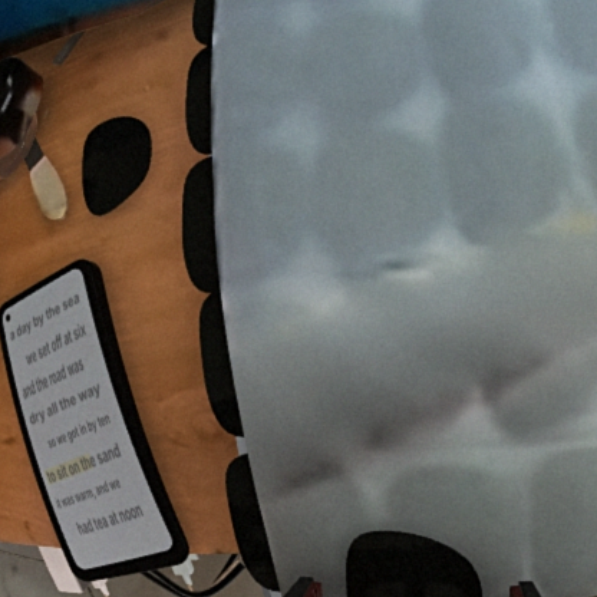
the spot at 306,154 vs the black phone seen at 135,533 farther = The black phone seen at 135,533.
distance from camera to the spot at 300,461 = 16.8 centimeters.
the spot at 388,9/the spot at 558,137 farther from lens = The spot at 388,9.
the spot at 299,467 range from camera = 16.8 centimeters.
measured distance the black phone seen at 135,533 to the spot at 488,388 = 19.5 centimeters.
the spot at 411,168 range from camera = 16.8 centimeters.
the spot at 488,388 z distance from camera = 15.2 centimeters.
